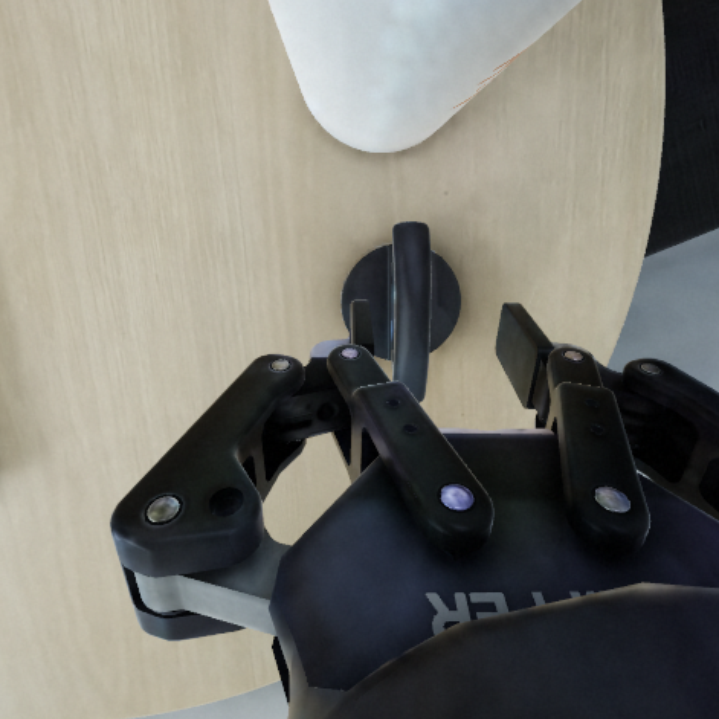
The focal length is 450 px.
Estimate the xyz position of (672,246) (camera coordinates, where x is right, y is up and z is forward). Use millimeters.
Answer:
(663, 244, 924)

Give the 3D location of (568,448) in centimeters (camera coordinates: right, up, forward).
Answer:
(4.0, -1.6, 8.7)

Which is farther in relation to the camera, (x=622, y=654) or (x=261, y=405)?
(x=261, y=405)

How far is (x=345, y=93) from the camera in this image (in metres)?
0.135

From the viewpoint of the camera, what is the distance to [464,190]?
9.91 inches

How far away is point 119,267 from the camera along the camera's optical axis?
261 mm

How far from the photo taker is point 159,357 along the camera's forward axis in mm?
279

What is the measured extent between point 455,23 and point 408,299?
136mm

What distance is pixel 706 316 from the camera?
61.0 cm

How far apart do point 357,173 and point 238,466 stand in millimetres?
205

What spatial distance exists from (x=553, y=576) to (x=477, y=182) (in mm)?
228

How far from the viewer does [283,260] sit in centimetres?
26.2

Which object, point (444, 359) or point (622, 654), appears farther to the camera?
point (444, 359)

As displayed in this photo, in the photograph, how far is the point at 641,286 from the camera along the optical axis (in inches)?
31.32

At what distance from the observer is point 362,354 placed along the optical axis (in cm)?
12.3

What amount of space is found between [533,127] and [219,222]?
0.187m

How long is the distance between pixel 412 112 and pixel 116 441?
26.5 centimetres

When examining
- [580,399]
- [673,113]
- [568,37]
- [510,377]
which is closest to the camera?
[580,399]

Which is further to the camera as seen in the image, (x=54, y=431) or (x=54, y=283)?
(x=54, y=431)

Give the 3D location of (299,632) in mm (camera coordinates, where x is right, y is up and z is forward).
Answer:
(-8, -37, 66)

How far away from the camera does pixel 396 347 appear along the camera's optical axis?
0.217m

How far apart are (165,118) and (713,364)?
1.947 ft

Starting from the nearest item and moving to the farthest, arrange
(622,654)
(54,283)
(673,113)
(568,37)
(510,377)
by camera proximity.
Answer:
(622,654), (510,377), (568,37), (54,283), (673,113)
